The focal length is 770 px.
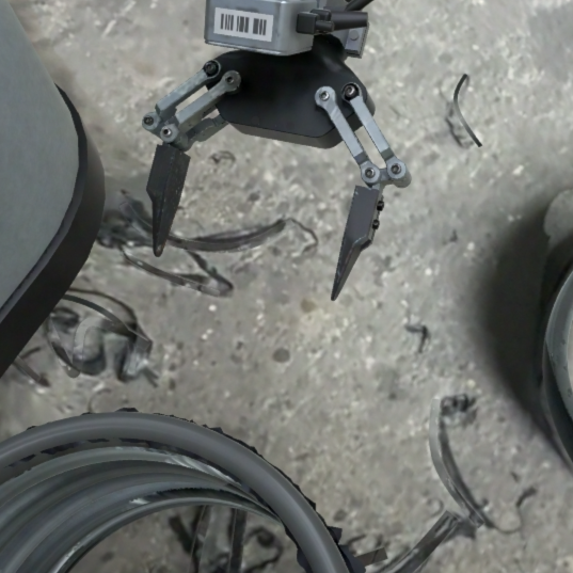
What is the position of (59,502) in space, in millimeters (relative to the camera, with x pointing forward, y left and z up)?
(473, 140, -133)

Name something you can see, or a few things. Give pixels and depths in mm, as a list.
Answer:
- dark grey ring (318, 561): 345 mm

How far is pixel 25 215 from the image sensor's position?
20.75 inches

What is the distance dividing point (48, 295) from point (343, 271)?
0.904 feet

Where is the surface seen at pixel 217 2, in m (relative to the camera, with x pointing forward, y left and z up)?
(0.344, 0.031, 0.126)

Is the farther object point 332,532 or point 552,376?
point 552,376

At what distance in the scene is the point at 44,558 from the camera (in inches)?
19.62

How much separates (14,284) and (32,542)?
17.7 centimetres

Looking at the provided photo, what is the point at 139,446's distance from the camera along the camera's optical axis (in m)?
0.398

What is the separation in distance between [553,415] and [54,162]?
1.302 ft

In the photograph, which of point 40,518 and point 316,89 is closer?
point 316,89

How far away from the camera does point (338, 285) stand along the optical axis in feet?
1.295

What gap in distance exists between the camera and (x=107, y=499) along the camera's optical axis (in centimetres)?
50.4

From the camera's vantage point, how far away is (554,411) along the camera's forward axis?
537 mm

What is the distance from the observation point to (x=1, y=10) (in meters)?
0.511

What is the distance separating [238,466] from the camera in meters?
0.370

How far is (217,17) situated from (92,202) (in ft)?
0.951

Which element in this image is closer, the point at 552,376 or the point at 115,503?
the point at 115,503
